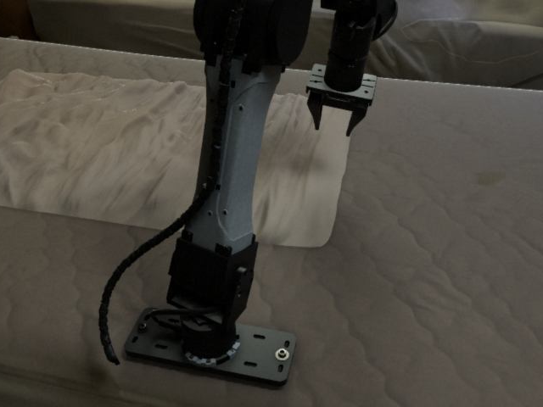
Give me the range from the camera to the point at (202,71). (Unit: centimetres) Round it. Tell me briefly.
The point at (202,71) sits about 131 cm away.

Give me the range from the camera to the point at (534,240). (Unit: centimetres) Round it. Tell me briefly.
The point at (534,240) sits about 79 cm away.

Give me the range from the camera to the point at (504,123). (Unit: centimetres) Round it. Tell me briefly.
The point at (504,123) sits about 109 cm away.

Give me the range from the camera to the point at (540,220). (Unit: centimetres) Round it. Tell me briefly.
The point at (540,220) sits about 83 cm away.

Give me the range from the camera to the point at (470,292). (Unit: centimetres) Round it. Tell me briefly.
The point at (470,292) sits about 71 cm away.

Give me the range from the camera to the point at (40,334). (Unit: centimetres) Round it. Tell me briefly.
The point at (40,334) sits about 66 cm away.

